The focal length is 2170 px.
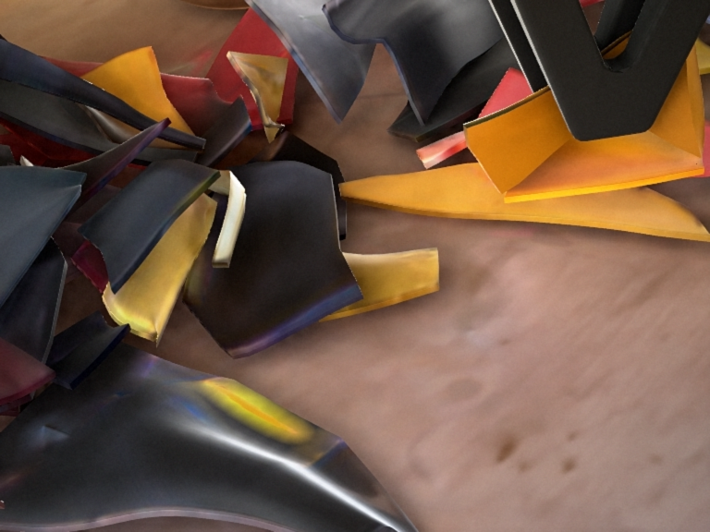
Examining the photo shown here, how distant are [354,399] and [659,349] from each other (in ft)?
0.200

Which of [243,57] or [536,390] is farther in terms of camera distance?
[243,57]

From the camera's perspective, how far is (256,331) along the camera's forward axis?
17.67 inches

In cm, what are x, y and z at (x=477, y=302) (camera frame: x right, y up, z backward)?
(2.6, -0.8, -45.4)

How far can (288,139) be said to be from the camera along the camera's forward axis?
20.10 inches

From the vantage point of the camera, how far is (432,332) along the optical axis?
0.447 meters

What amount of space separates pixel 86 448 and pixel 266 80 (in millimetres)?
144

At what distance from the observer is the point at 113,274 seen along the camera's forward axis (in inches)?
17.29

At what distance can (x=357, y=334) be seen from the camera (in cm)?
45.0

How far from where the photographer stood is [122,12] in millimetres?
607

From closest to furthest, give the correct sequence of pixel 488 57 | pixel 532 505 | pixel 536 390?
pixel 532 505
pixel 536 390
pixel 488 57

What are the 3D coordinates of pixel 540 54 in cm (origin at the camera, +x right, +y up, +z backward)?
(3.2, 3.6, -37.6)

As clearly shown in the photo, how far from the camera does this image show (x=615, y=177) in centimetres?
39.7

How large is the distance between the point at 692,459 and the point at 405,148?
14.2cm

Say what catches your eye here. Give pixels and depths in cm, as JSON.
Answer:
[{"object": "salmon scrap", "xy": [431, 154], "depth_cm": 50.1}]

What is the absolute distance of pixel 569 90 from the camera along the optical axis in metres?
0.381

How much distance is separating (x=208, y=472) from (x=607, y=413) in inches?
3.03

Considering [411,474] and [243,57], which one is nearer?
[411,474]
